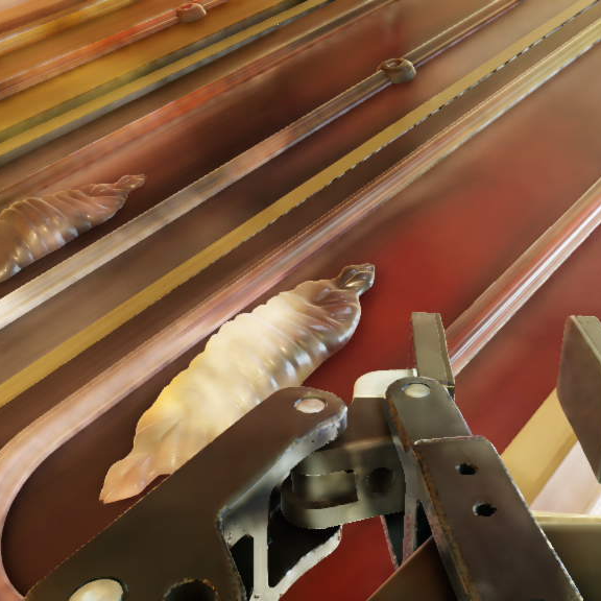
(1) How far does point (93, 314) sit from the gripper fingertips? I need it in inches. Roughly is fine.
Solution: It measures 10 inches.
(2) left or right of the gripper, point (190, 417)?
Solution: Left!
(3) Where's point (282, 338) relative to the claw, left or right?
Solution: Left, judging by the image.
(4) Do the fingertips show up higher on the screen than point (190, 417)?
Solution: Yes.
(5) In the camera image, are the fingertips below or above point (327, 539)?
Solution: In the camera image, the fingertips are above point (327, 539).
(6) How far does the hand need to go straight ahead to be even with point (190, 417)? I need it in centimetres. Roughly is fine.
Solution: That'd be 8 centimetres.
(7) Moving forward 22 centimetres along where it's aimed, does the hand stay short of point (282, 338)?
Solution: No
